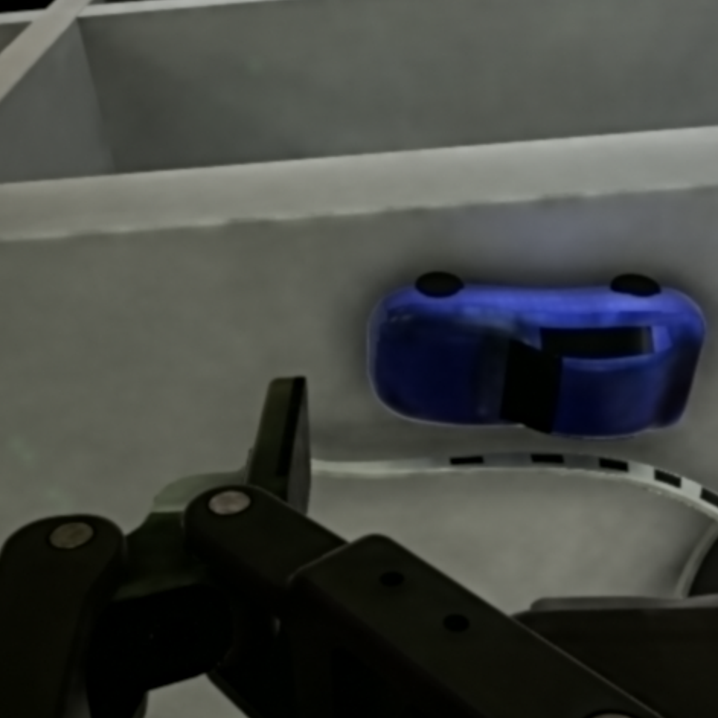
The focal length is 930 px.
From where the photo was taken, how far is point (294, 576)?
9.5 centimetres

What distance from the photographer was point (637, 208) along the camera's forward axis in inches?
7.32

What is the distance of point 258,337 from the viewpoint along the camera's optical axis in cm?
20.4

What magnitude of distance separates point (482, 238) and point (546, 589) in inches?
4.31

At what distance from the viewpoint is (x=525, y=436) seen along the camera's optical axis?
22.0 centimetres

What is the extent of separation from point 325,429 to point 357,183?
5.9 cm

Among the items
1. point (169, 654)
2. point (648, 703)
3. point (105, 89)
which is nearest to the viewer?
point (648, 703)

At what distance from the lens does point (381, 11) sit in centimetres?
35.0

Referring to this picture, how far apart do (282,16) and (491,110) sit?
3.53 inches

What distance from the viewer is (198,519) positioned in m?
0.11

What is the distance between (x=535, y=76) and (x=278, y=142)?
10.6 cm

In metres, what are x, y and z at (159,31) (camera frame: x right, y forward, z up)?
(-0.076, 0.354, 0.125)

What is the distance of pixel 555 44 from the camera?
35.7cm

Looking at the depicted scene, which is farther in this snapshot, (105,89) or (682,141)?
(105,89)

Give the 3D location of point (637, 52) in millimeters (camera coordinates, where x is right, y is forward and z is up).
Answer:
(108, 359, 119)

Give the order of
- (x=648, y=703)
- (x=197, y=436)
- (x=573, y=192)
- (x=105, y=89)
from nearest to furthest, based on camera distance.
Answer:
1. (x=648, y=703)
2. (x=573, y=192)
3. (x=197, y=436)
4. (x=105, y=89)

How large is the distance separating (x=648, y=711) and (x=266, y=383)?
0.477ft

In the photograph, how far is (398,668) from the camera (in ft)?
0.27

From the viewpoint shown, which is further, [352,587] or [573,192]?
[573,192]

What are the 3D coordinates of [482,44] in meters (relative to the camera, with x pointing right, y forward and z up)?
(0.048, 0.357, 0.121)

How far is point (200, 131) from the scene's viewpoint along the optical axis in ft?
1.24

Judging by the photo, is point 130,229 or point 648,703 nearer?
point 648,703

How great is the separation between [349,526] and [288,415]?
103mm
